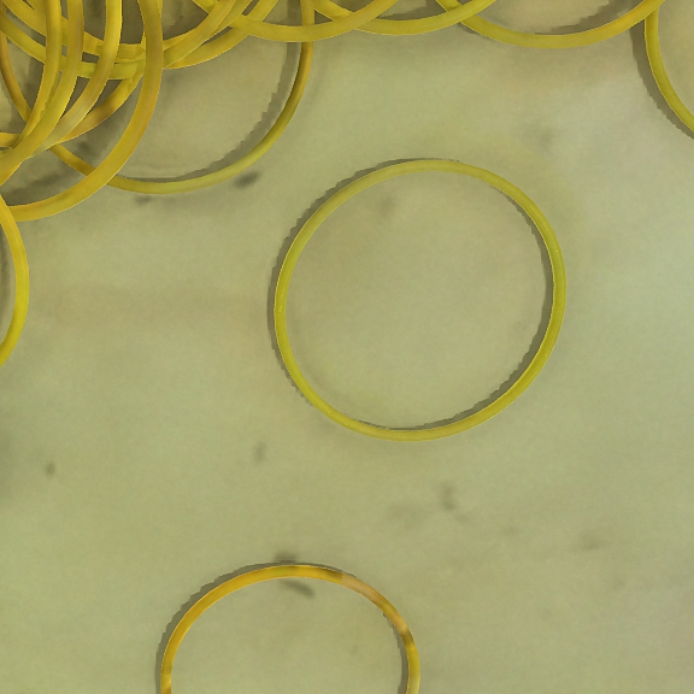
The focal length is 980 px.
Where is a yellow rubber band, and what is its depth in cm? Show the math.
Pixel: (299, 243)
Opposite edges: (314, 406), (525, 195)
Apparent size = √((525 - 314)² + (406 - 195)²) = 298 px
Real size ≈ 4.7 cm
Distance from the camera = focal length · real size / apparent size = 980 · 4.7 / 298 = 15.5 cm
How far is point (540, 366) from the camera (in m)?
0.16
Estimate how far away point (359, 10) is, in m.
0.14
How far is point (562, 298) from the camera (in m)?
0.16
